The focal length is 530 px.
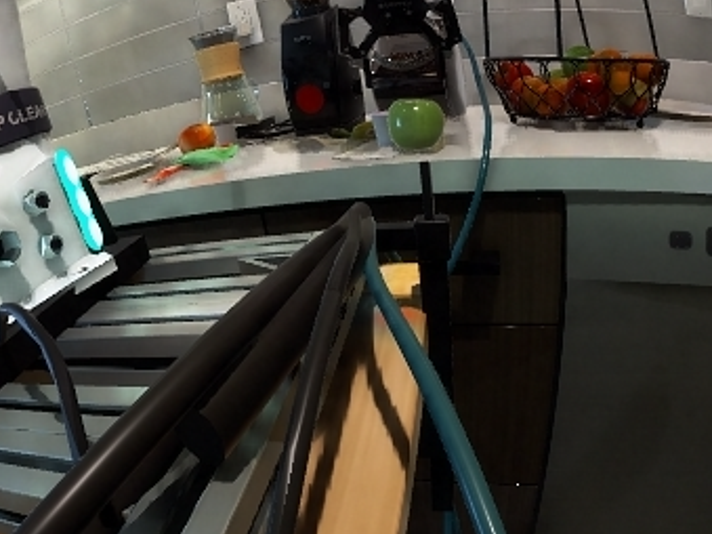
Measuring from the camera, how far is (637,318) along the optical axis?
602mm

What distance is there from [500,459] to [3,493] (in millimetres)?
726

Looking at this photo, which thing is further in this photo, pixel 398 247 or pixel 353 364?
pixel 398 247

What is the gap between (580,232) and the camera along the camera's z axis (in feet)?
1.92

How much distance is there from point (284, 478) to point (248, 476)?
35 mm

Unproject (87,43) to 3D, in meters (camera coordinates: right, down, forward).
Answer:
(-0.693, -0.634, 1.222)

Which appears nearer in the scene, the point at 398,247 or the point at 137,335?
the point at 137,335

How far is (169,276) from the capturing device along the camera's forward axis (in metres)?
0.38

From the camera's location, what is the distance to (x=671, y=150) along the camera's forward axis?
0.57 meters

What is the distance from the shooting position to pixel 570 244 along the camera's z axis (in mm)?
593

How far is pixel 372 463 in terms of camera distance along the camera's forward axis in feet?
0.69

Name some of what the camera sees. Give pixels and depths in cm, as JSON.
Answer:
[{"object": "coffee maker", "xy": [219, 57], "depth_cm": 103.7}, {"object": "dishwasher door", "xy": [671, 305], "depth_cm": 58.5}, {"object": "green apple", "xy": [427, 118], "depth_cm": 62.3}]

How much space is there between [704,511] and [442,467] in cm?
65.0

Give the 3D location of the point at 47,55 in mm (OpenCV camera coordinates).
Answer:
(-842, -640, 1253)

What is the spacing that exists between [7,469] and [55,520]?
0.10 metres

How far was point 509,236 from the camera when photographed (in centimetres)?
62.2

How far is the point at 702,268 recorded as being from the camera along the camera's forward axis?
0.55 meters
